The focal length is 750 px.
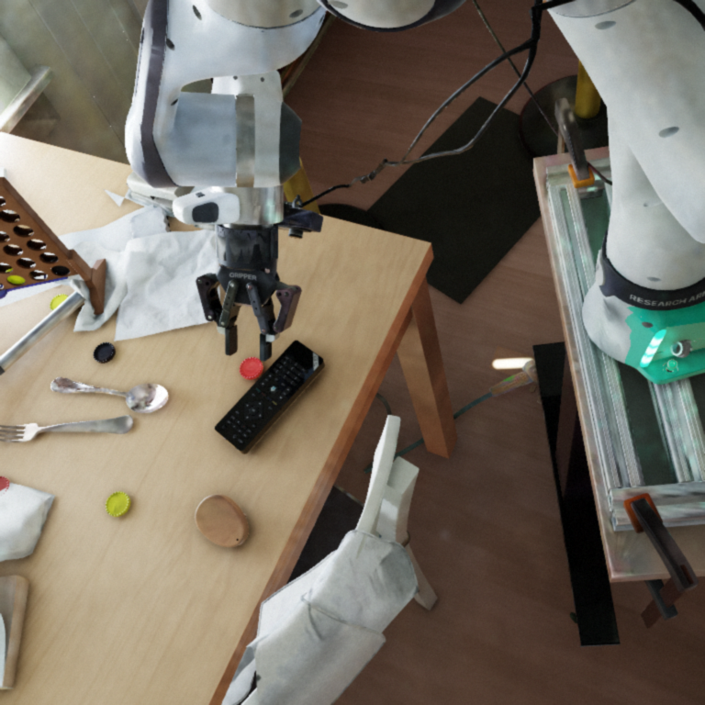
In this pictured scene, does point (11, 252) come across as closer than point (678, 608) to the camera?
Yes

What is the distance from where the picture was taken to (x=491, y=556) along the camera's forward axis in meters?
1.560

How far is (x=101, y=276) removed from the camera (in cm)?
112.8

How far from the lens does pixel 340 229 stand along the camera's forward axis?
1.097 metres

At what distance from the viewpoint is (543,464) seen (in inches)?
64.18

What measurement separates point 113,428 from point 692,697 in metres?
1.149

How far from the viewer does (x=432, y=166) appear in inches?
81.81

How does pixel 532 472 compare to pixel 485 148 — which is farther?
pixel 485 148

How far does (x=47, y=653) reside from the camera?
34.90 inches

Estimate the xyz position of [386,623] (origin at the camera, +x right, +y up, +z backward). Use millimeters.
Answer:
(33, -259, -713)

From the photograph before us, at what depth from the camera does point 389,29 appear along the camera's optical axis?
45.0 centimetres

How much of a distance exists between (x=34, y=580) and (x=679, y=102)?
88.0 centimetres

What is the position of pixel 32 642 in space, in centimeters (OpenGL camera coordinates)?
(-38.5, -34.8, -89.6)

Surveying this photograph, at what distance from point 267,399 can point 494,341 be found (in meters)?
0.953

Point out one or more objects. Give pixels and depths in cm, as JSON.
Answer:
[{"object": "brown game rack", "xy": [24, 244], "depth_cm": 101.8}, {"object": "spatula", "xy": [34, 333], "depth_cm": 108.0}, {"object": "black remote", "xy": [262, 416], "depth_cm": 94.8}, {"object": "silver spoon", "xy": [143, 397], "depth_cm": 102.6}, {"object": "crumpled white paper", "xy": [120, 288], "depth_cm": 111.0}]

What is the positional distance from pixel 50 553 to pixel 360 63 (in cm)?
185.3

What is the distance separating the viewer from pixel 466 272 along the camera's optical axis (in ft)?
6.216

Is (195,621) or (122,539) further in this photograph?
(122,539)
